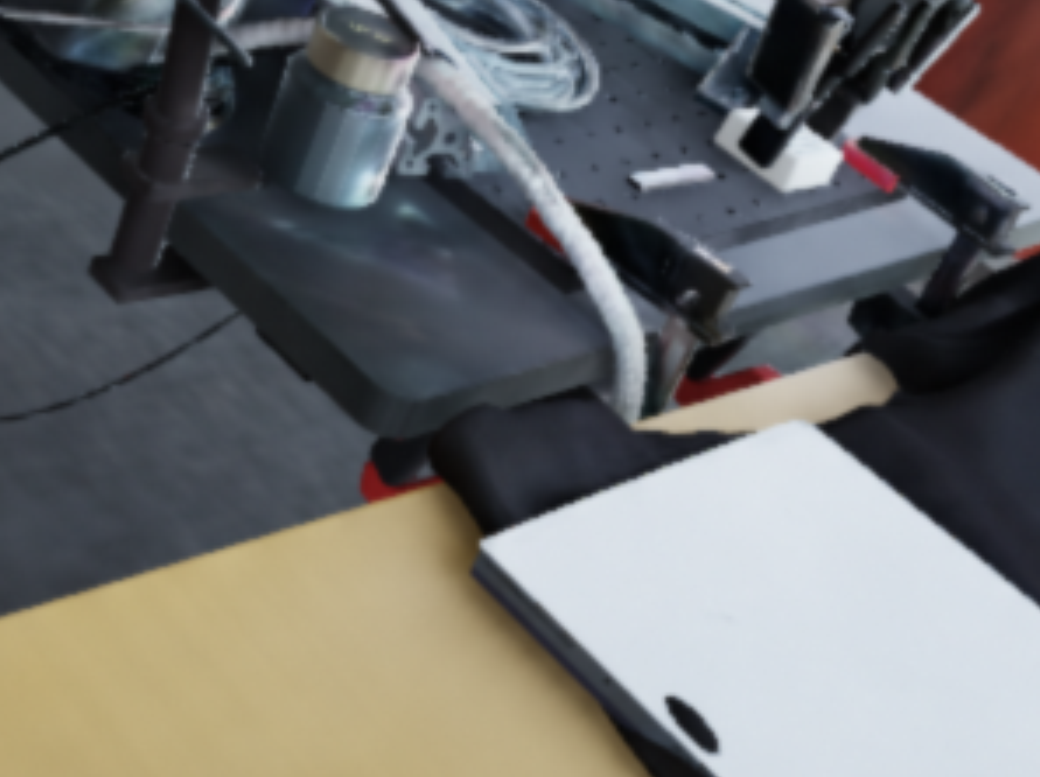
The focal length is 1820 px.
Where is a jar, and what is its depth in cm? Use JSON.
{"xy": [344, 166], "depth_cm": 79.5}
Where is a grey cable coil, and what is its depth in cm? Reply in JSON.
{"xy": [555, 82], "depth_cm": 91.8}
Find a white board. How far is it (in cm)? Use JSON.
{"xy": [842, 621], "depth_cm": 64.0}
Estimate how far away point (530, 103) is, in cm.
89.8
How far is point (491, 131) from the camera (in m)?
0.796
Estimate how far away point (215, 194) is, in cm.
78.8
